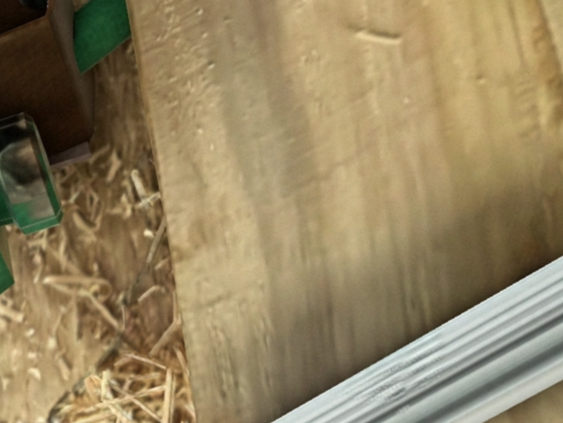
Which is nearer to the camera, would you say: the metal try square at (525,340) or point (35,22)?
The metal try square at (525,340).
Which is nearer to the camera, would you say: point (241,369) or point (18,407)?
Point (241,369).
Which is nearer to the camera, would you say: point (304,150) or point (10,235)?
Point (304,150).
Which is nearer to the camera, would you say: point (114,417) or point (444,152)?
Point (444,152).
